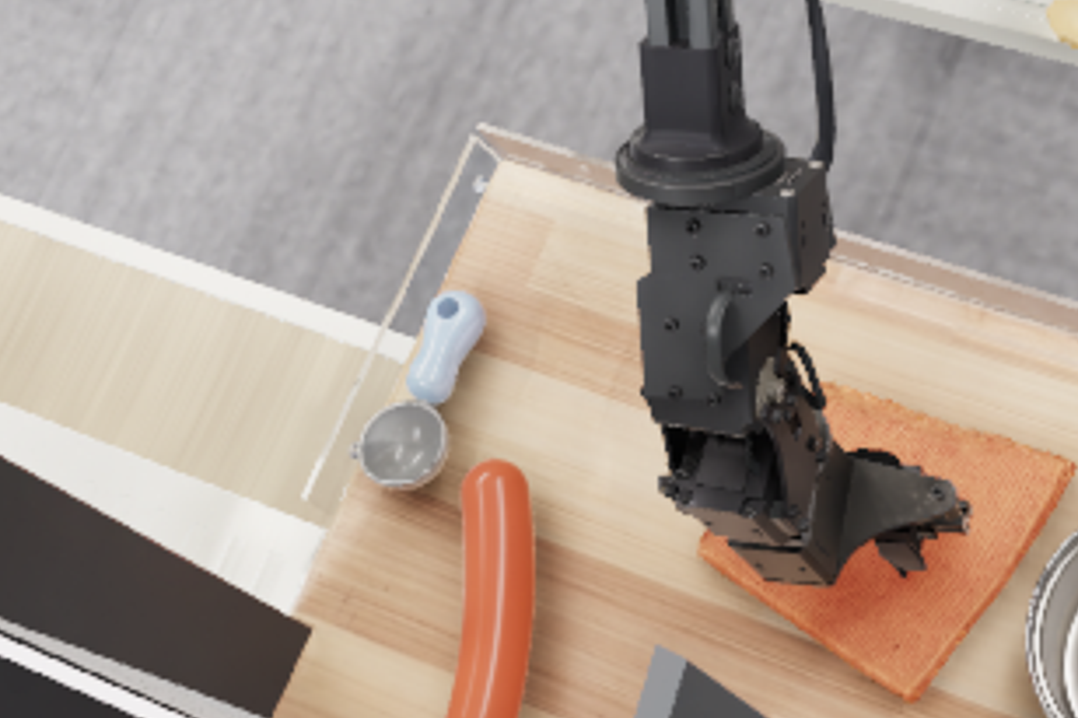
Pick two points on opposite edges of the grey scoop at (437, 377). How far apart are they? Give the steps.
True size ≈ 8.2 cm
Edges: (383, 486), (475, 301)
Apparent size = sqrt((475 - 383)^2 + (486 - 301)^2) = 207 px
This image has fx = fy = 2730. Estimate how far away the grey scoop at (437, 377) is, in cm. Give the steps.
Distance = focal length * true size / apparent size = 2730 * 8.2 / 207 = 108.1 cm
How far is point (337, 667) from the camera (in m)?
1.060
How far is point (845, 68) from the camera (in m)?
1.766
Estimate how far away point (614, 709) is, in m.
1.015
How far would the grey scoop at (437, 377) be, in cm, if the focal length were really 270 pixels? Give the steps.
Distance = focal length * true size / apparent size = 270 * 8.2 / 207 = 10.7 cm
